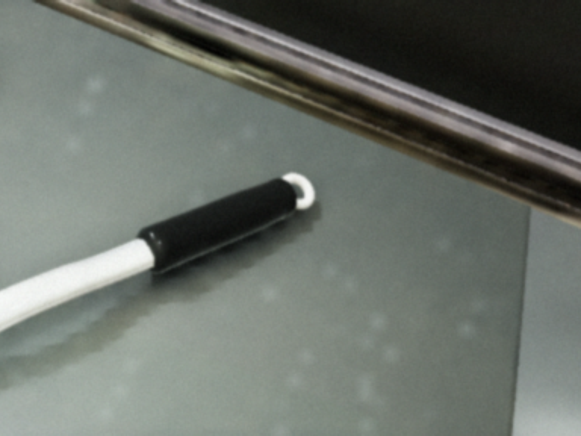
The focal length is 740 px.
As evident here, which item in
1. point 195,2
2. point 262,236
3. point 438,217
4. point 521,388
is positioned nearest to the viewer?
point 521,388

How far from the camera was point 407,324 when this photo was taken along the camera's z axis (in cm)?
23.3

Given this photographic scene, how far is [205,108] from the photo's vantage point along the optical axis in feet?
0.951

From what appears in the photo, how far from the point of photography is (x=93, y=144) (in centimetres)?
26.1

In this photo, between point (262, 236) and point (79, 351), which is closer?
point (79, 351)

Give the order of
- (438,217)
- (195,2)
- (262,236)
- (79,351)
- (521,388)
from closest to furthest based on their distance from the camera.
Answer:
(79,351) → (521,388) → (262,236) → (438,217) → (195,2)

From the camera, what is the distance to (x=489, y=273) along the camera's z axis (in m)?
0.257

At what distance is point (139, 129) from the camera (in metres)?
0.272

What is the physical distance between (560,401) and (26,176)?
0.182m

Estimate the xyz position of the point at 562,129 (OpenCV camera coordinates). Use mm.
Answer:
(107, -35, 299)

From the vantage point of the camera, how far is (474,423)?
21.2 cm

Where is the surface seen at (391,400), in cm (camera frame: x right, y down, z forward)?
(2.8, 5.1, 21.1)

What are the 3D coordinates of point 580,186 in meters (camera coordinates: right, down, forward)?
(0.106, -0.011, 0.277)

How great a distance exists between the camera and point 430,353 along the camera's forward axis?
226mm

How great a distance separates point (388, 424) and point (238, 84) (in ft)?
0.517

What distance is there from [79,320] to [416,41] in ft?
0.564

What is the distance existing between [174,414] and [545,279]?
0.141 metres

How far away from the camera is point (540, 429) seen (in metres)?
0.217

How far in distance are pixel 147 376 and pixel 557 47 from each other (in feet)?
0.617

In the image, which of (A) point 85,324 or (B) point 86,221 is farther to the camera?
(B) point 86,221

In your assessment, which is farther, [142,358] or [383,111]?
[383,111]

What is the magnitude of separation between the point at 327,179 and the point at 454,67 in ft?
0.239

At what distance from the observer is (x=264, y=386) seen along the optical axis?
0.672 ft
